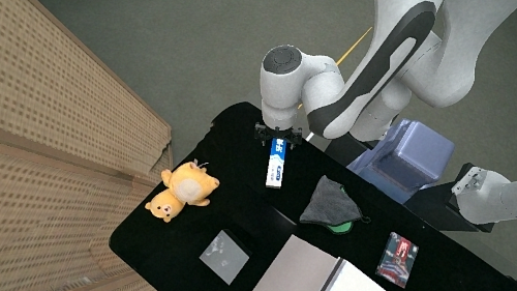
Prompt: Width of the gray box near [218, 255] please. Round it.
Response: 12 centimeters

